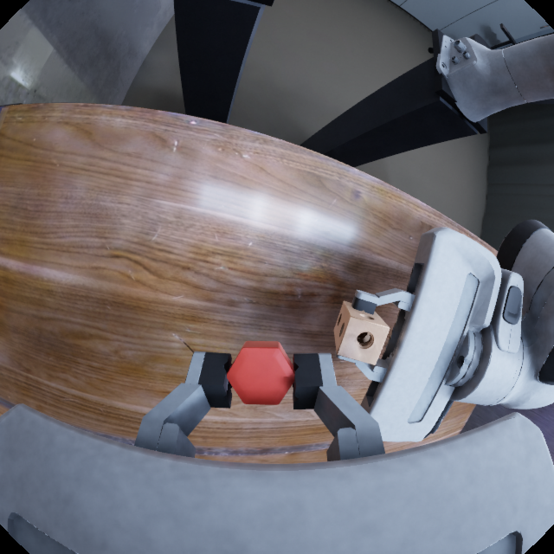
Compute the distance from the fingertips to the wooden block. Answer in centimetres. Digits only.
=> 9.0
